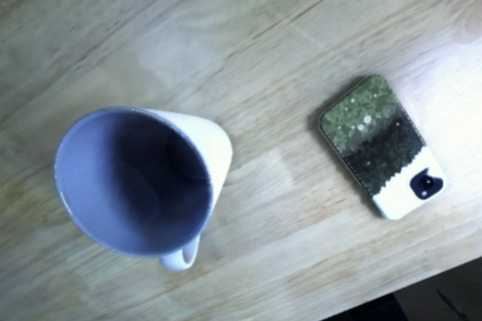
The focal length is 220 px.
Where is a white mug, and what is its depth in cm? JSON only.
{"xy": [140, 200], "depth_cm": 16.9}
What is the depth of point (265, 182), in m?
0.249
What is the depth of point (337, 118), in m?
0.219
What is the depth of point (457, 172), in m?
0.245
